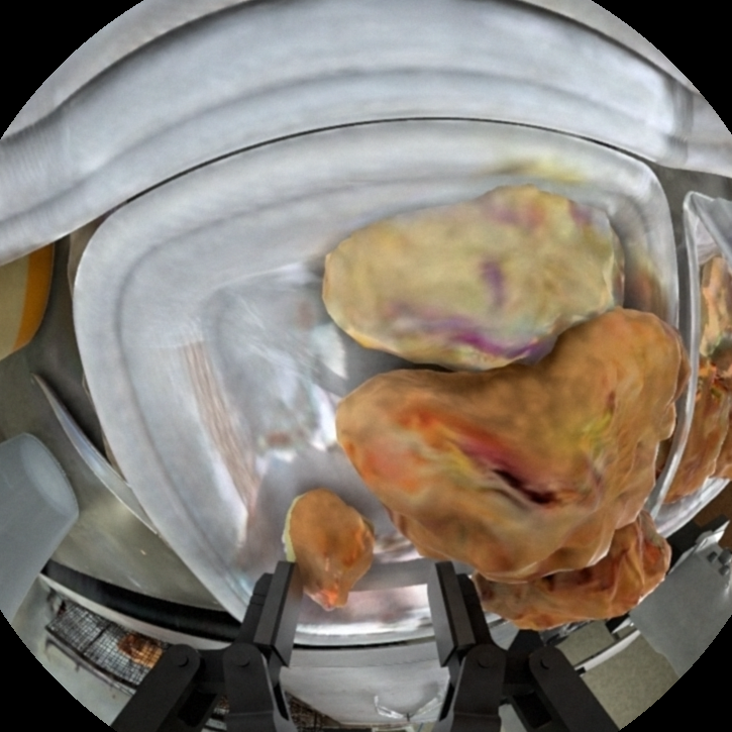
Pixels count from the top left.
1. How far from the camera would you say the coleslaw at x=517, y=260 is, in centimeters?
6.3
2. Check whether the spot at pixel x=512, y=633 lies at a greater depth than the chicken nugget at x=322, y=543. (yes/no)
Yes.
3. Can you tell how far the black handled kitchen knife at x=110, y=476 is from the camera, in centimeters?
11.1
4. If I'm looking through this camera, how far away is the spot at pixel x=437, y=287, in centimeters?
6.6
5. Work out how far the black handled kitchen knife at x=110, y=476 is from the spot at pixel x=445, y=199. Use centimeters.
18.9
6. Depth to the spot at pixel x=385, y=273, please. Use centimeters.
6.8
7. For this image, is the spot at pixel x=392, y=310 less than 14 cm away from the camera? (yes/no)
Yes.
